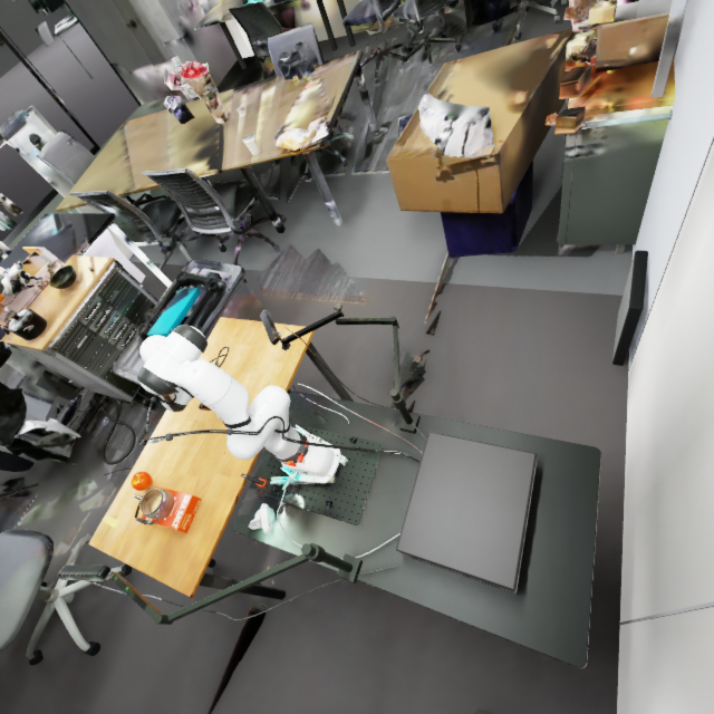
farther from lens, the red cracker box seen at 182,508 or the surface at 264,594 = the surface at 264,594
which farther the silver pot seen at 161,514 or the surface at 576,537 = the silver pot seen at 161,514
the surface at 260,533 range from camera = 1.58m
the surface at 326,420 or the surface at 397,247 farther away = the surface at 397,247
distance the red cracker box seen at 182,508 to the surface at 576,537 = 1.39m
